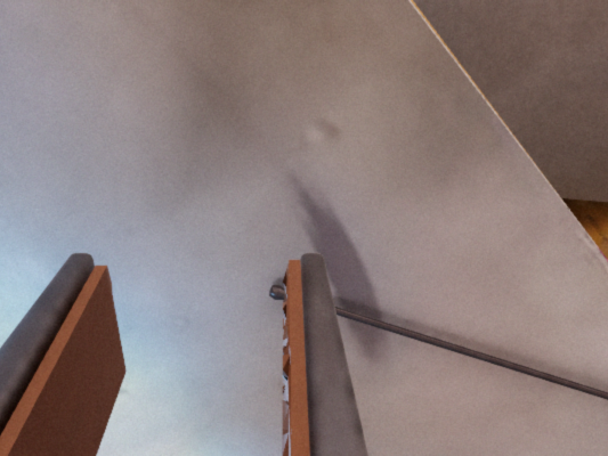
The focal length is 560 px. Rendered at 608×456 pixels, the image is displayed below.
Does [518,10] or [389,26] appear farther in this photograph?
[518,10]

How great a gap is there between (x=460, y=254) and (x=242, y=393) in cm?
7.3

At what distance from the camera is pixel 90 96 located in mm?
115

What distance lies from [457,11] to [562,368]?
1.169 feet

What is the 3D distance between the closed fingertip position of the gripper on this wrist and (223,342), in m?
0.051

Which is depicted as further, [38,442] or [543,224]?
[543,224]

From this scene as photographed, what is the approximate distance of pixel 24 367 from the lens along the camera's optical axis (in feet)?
0.230

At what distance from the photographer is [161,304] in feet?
0.469

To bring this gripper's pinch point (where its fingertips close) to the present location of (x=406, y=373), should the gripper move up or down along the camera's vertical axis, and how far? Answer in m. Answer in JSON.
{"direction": "down", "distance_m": 0.025}

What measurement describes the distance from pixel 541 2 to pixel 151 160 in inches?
16.45

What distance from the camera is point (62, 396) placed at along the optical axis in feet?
0.244

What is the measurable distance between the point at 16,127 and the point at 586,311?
0.478 feet

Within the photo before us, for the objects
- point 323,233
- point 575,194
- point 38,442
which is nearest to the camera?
point 38,442

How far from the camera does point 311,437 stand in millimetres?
62

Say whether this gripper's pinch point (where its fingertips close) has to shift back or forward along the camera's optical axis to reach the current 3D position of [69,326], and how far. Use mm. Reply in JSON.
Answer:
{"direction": "back", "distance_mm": 22}

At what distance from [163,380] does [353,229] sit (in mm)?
71

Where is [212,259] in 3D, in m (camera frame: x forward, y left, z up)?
(0.136, 0.023, -0.008)

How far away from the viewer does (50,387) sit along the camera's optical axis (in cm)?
7.1

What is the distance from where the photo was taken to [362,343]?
15.1 centimetres

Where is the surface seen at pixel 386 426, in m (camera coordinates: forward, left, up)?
(0.168, -0.025, -0.060)

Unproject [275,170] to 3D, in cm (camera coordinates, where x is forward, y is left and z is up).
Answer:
(12.5, 0.6, 1.3)

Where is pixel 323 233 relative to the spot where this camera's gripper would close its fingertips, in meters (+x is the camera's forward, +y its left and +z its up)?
(0.032, -0.023, 0.015)

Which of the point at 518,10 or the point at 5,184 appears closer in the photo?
the point at 5,184

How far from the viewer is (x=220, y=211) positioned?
0.130m

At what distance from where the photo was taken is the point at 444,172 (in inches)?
4.97

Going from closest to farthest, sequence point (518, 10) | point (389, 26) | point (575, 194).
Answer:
point (389, 26)
point (518, 10)
point (575, 194)
